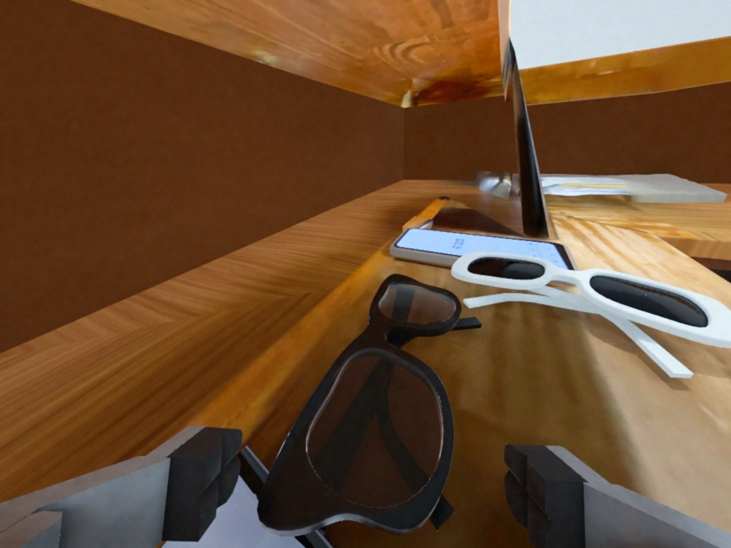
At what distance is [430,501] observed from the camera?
7.7cm

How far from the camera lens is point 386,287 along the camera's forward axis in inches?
7.15

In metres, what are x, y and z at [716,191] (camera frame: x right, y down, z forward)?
(0.655, -0.154, 0.473)

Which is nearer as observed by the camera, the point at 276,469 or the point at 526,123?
the point at 276,469

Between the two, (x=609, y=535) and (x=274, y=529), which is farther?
(x=274, y=529)

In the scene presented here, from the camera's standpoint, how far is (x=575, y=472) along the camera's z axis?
5.9 cm

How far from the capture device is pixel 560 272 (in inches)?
7.29

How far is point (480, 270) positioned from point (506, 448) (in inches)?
6.19

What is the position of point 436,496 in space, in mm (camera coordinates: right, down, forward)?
(22, 69, 78)

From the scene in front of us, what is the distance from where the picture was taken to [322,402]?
10.2 centimetres

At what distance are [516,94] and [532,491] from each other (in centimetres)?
37.2

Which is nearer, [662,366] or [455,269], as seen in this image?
[662,366]

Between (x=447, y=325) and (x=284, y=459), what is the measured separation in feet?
0.329

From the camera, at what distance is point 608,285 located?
170mm

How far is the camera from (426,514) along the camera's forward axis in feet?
0.246

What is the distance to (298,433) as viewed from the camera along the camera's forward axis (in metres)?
0.093

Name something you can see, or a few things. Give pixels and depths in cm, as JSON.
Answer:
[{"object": "black rectangular panel", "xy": [535, 196], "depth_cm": 32.3}, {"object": "papers", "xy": [579, 188], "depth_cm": 52.7}, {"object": "white rectangular sunglasses", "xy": [679, 308], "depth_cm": 15.0}, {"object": "black cat eye sunglasses", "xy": [381, 407], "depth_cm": 10.0}]

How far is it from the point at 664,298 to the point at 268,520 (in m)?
0.236
